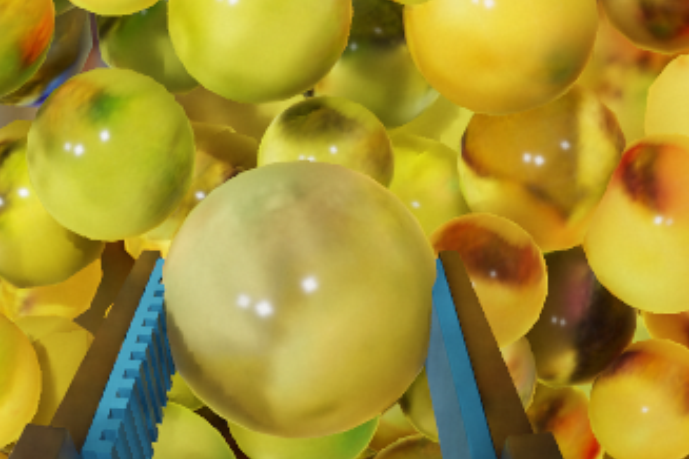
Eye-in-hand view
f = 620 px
1. Not the length, the width: how wide is the yellow citrus fruit located at (306, 318), in inches?
1.7 in
